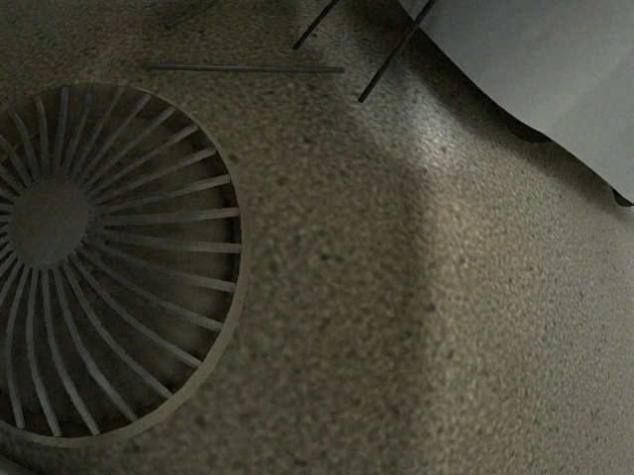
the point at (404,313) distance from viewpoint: 0.235 metres
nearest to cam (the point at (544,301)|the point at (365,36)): the point at (544,301)
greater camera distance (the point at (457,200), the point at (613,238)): the point at (613,238)
